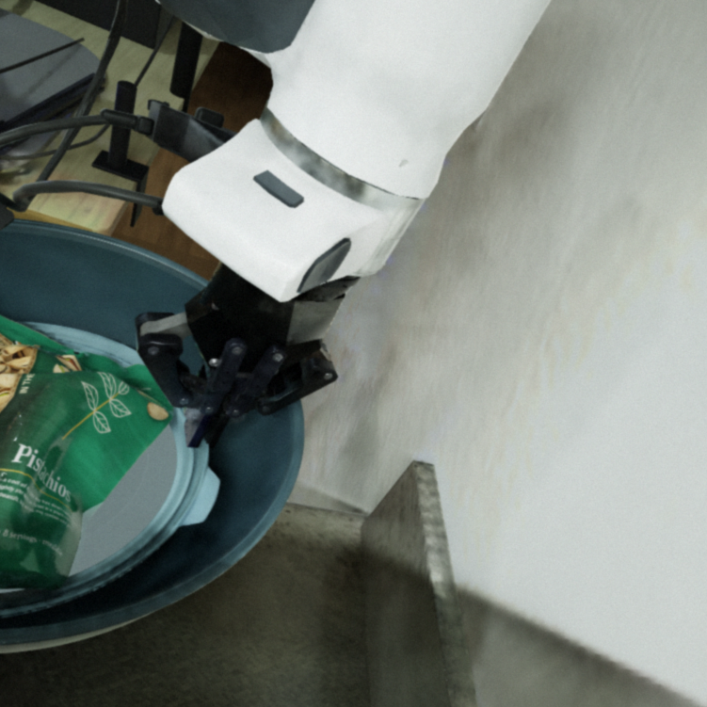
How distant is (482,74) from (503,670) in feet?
0.94

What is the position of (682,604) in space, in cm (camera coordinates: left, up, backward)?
(-12.3, -9.4, -20.9)

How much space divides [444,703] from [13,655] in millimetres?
247

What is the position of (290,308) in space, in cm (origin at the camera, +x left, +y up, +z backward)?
(3.2, 2.3, -27.9)

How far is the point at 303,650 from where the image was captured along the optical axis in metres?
0.39

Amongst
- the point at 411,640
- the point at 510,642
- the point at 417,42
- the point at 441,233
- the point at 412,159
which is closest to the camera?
the point at 417,42

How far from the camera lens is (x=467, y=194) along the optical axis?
0.48m

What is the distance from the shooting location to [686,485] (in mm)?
219

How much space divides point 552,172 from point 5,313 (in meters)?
0.40

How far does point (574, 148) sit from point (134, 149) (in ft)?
2.07

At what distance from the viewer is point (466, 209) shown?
0.48 m

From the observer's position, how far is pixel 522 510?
308 mm

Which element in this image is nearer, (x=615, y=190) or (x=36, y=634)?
(x=36, y=634)

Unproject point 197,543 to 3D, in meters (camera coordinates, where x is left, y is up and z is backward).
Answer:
(0.100, -0.122, -0.355)

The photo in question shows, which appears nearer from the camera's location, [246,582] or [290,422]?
[290,422]

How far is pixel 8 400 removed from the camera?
301 mm

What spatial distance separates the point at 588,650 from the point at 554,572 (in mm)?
38

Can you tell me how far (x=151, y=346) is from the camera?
0.984ft

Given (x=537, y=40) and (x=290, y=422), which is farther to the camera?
(x=537, y=40)

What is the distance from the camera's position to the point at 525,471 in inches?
12.37

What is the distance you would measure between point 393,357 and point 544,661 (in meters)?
0.32

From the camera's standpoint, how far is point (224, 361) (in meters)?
0.32

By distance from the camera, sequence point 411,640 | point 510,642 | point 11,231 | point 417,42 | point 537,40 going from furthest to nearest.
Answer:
point 537,40 > point 11,231 > point 411,640 > point 510,642 > point 417,42
